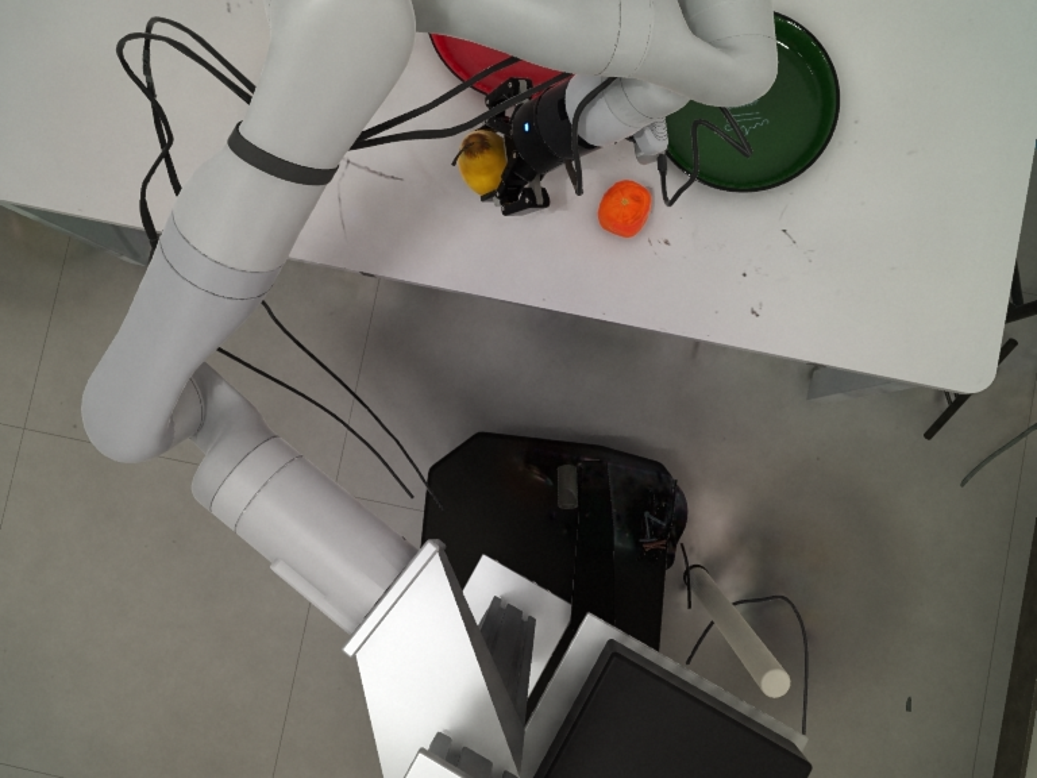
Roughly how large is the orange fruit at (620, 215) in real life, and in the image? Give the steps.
Actual size ≈ 6.8 cm
Edges: (612, 233), (637, 183)
Apparent size = √((637 − 612)² + (233 − 183)²) = 56 px
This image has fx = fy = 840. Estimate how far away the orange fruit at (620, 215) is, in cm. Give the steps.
Depth = focal length × actual size ÷ apparent size = 840 × 6.8 ÷ 56 = 102.0 cm
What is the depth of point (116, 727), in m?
1.58
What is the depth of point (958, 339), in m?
1.00
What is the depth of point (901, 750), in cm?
151.9
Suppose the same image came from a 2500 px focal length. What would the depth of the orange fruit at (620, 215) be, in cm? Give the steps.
Depth = focal length × actual size ÷ apparent size = 2500 × 6.8 ÷ 56 = 303.6 cm
